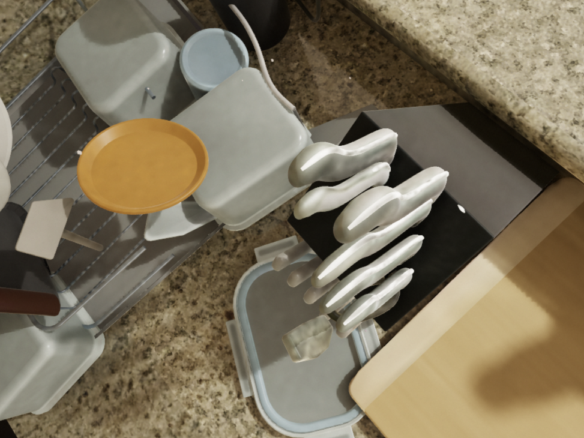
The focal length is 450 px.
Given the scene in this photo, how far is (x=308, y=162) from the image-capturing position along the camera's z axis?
9.11 inches

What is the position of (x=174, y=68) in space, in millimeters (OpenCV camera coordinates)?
(-139, -178, 536)

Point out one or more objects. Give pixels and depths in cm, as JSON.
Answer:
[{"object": "knife", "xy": [385, 208], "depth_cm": 21.8}, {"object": "translucent block", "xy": [301, 338], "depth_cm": 31.1}]

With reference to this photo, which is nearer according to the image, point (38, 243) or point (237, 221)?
point (38, 243)

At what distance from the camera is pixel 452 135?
40.3cm

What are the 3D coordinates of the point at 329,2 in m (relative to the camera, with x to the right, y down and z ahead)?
(0.050, -0.284, 0.597)

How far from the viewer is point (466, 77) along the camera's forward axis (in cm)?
42.9

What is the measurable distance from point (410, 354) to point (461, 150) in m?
0.220

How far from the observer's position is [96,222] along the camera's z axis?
604mm

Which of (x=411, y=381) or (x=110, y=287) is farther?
(x=110, y=287)

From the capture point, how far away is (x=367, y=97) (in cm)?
56.0

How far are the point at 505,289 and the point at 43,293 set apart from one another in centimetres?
48.1

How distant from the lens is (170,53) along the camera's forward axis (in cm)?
52.3

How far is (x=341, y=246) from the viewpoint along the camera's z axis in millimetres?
238

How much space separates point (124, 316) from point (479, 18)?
1.702 ft

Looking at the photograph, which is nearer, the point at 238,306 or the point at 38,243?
the point at 38,243

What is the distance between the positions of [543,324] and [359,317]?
0.292 m

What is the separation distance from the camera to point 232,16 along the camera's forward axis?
531mm
